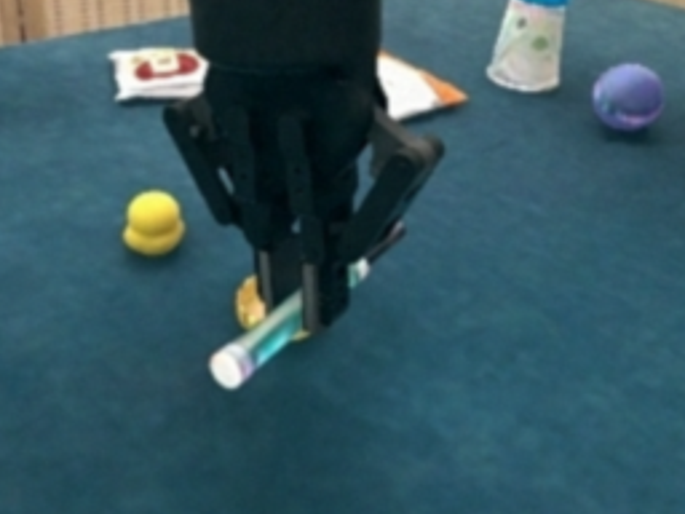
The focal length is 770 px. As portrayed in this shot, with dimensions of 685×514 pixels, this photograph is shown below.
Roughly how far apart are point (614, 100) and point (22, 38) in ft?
3.56

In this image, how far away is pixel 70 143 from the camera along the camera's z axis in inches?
22.17

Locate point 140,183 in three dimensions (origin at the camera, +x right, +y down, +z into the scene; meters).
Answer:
(-0.137, -0.051, 0.524)

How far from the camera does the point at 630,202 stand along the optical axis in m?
0.56

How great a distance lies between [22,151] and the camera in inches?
21.54

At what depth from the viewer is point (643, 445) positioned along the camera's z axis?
0.36m

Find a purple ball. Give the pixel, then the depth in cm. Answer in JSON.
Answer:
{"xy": [632, 100], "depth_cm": 62.5}

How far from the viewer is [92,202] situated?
0.50 m

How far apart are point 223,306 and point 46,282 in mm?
98

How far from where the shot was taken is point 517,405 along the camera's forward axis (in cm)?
38.0

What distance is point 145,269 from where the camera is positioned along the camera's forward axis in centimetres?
44.5

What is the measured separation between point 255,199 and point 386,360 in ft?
0.40

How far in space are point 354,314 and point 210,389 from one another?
0.09 metres

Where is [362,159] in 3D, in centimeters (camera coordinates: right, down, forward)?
(1.5, -7.5, 58.0)

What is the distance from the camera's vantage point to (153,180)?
52.8 centimetres

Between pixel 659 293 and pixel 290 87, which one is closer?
pixel 290 87
